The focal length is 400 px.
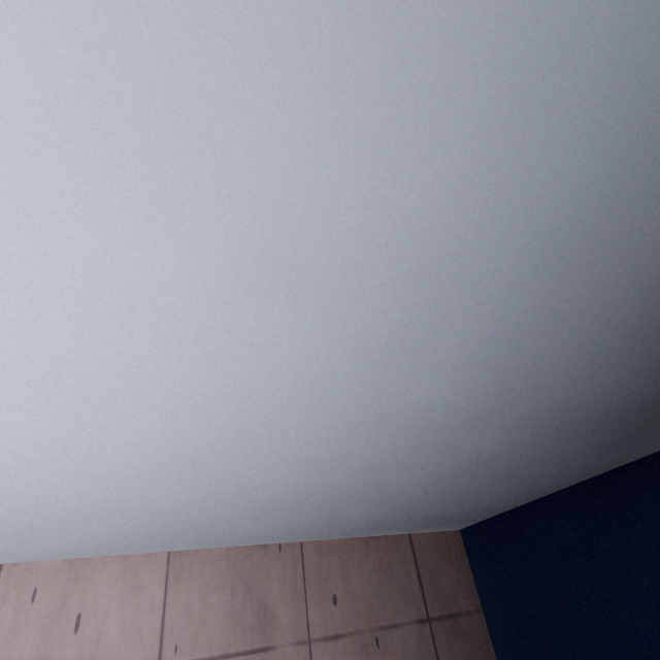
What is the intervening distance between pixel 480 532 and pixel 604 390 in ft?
3.809

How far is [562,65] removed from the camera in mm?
247

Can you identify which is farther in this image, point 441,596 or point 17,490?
point 441,596

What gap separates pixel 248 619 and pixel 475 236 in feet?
4.606

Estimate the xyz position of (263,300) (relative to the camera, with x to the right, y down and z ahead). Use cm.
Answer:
(-6.4, -2.8, 38.6)

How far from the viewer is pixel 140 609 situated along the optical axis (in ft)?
3.916

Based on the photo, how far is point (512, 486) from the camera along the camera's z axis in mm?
1157

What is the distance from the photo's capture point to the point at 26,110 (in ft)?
0.757

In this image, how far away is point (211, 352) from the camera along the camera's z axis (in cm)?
44.4

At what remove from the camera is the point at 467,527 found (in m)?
1.654

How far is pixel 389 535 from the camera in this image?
5.183 ft

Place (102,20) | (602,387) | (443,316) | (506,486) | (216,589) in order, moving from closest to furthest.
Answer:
(102,20) → (443,316) → (602,387) → (506,486) → (216,589)

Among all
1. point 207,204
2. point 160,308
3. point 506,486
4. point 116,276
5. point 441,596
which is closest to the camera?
point 207,204

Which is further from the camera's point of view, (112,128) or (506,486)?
(506,486)

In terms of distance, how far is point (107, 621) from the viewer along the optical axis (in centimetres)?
115.4

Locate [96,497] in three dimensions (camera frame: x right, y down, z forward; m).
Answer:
(-0.457, 0.328, 0.788)

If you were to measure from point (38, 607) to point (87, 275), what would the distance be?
128.9cm

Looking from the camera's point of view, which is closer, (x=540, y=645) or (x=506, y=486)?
(x=506, y=486)

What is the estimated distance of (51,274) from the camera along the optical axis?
32.9 cm

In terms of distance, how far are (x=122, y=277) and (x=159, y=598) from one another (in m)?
1.279

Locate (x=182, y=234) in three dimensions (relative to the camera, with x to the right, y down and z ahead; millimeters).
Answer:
(-115, -74, 313)

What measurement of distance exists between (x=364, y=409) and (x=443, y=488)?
0.606 m

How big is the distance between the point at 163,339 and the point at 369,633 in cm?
141.8
